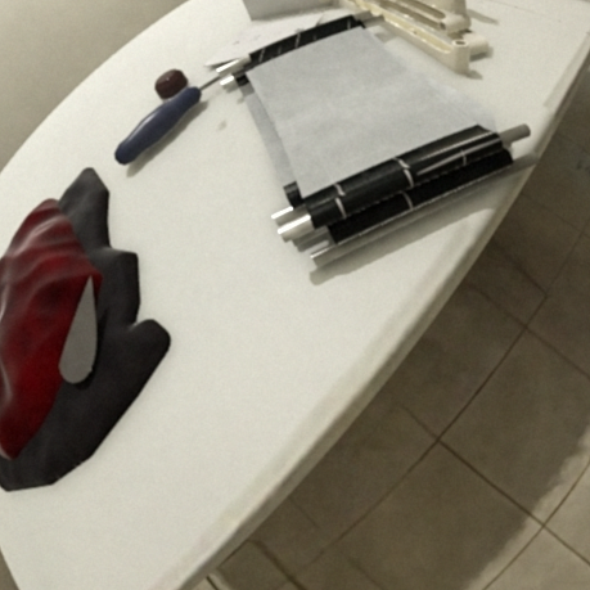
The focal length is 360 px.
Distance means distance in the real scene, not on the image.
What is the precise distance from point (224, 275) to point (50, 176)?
0.417 meters

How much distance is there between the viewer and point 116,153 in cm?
33.2

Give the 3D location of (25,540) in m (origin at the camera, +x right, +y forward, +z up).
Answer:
(-0.266, 0.219, -0.231)

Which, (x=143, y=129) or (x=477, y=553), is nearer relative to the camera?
(x=143, y=129)

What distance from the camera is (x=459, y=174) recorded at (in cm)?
19.6

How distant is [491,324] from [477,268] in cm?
18.0

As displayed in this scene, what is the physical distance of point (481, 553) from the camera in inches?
25.87

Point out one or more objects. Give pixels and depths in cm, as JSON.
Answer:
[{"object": "dark red bag", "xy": [49, 339], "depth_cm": 25.1}, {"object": "grey fabric panel", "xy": [355, 127], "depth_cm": 23.4}, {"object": "blue handled screwdriver", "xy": [147, 136], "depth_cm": 33.5}]

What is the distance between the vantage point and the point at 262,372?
0.213 meters

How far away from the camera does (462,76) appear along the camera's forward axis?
0.264 meters

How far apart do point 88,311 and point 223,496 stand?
16.6cm

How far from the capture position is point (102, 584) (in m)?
0.184

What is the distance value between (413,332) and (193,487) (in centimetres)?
16.6

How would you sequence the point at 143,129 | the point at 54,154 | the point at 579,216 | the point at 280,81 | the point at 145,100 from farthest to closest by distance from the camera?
the point at 579,216 > the point at 54,154 > the point at 145,100 > the point at 143,129 > the point at 280,81

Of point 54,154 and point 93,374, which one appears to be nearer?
point 93,374

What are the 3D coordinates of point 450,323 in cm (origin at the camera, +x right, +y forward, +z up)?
(43.0, 93.0, -7.9)

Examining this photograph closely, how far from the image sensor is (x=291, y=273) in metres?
0.234

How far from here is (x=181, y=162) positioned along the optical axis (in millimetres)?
327
